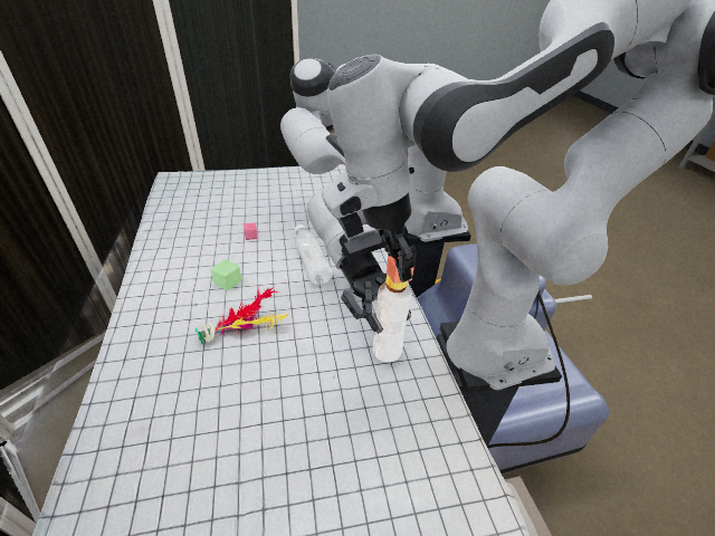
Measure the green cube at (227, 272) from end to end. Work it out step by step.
Actual span ≈ 7.7 cm
Opposite edges: (214, 283), (238, 265)
Span in the image = √((238 − 214)² + (283 − 265)²) = 30 px
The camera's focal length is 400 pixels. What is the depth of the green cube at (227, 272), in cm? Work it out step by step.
Depth = focal length × actual span / span in the image = 400 × 7.7 / 30 = 102.7 cm
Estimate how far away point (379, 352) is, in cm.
81.9
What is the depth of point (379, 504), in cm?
62.4
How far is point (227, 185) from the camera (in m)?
1.383
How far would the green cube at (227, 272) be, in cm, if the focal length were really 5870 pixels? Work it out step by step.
Depth = focal length × actual span / span in the image = 5870 × 7.7 / 30 = 1506.6 cm
